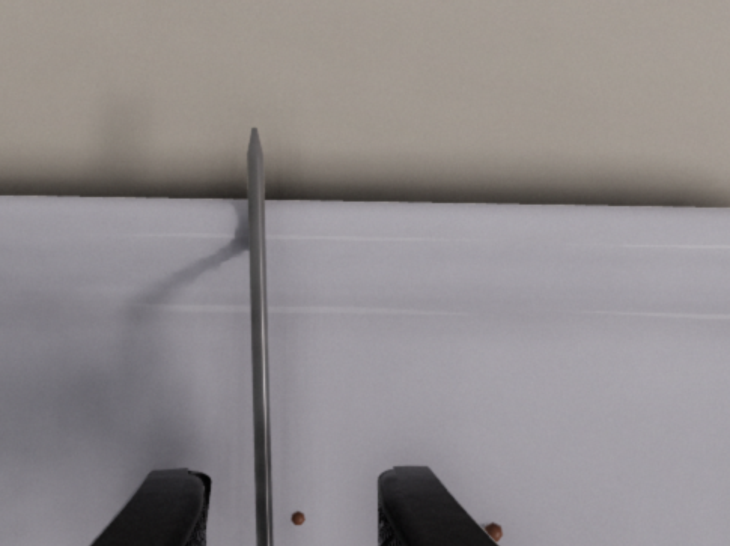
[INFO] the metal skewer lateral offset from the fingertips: left 0.005m
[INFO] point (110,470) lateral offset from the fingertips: left 0.030m
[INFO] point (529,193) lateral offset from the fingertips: right 0.041m
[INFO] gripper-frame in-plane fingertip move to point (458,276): right 0.027m; up 0.025m
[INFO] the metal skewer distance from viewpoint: 0.134m
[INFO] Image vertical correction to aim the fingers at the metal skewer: up
